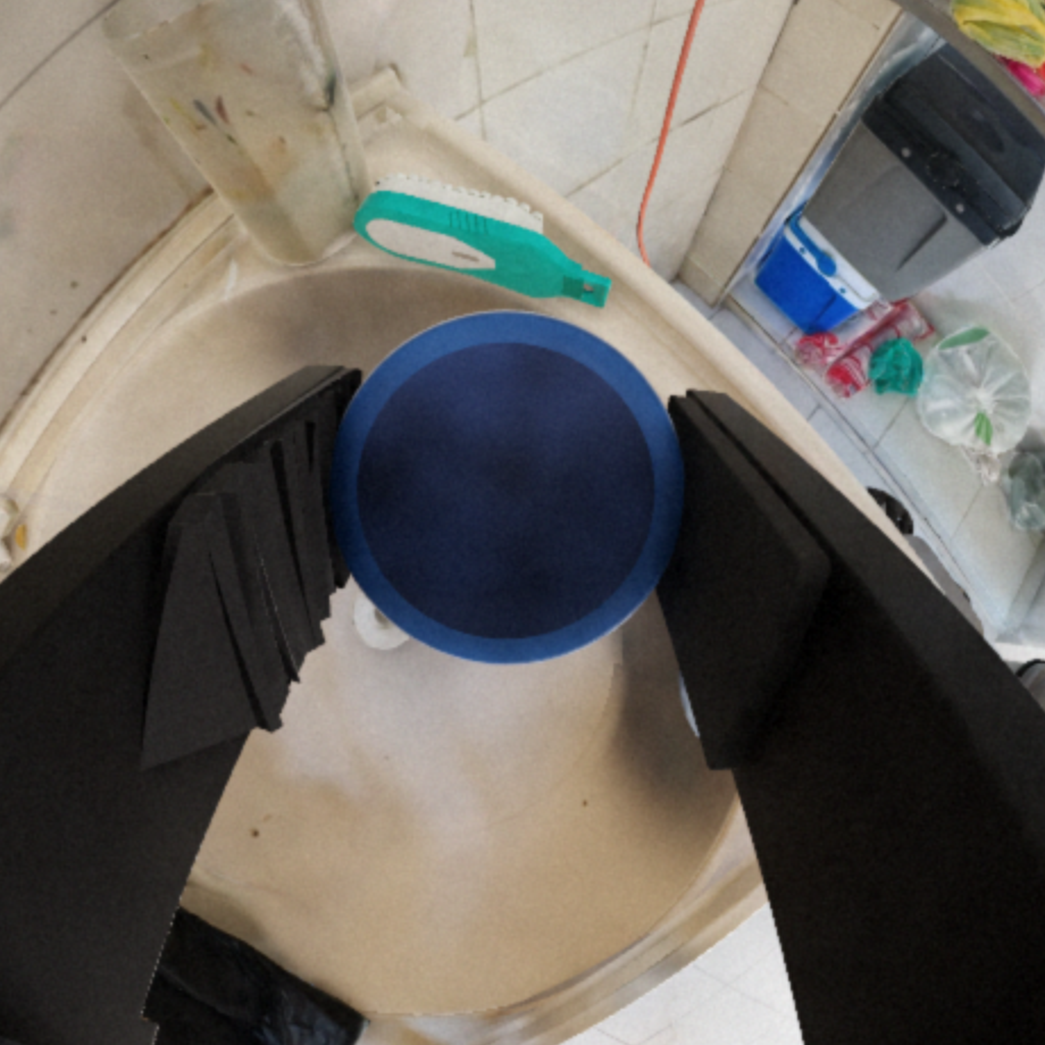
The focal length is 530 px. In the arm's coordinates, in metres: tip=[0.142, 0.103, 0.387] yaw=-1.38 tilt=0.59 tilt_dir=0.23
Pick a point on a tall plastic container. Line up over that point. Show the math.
Tall plastic container: at (244, 89)
Spot straight below the gripper: (526, 546)
Gap right in the picture ≈ -0.113 m
Gap up in the picture ≈ 0.144 m
Picture right, in the arm's axes = (cos(yaw), sin(yaw)) = (cos(-1.38), sin(-1.38)) = (0.190, -0.982)
Picture up, in the arm's axes = (-sin(yaw), cos(yaw)) = (0.982, 0.190)
Move = gap right · picture right + gap up · picture up = -0.113 · (0.190, -0.982) + 0.144 · (0.982, 0.190) = (0.120, 0.138) m
New position = tip + move = (0.142, 0.103) + (0.120, 0.138) = (0.262, 0.241) m
Distance to move = √(0.120² + 0.138²) = 0.183 m
Lined up to begin with (within 0.02 m)? 0.183 ≥ 0.02, so no
